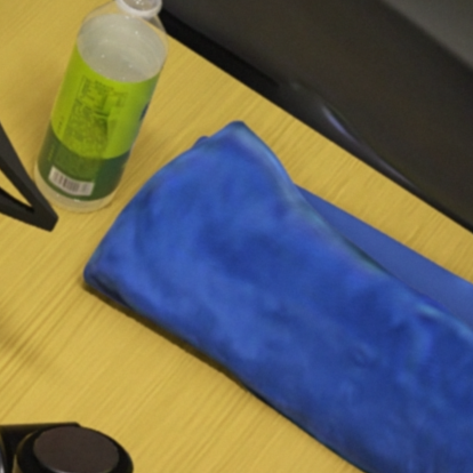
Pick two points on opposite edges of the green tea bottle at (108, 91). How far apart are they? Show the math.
Real size ≈ 6.3 cm
Opposite edges: (62, 75), (148, 105)
Size in pixels = √((148 - 62)² + (105 - 75)²) = 91 px
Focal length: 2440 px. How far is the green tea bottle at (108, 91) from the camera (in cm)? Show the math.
Distance = focal length · real size / size in pixels = 2440 · 6.3 / 91 = 168.9 cm
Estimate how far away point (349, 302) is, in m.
1.739
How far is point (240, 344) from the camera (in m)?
1.711
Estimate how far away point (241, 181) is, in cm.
179.5
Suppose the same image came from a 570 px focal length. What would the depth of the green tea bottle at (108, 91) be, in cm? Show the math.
Distance = focal length · real size / size in pixels = 570 · 6.3 / 91 = 39.5 cm
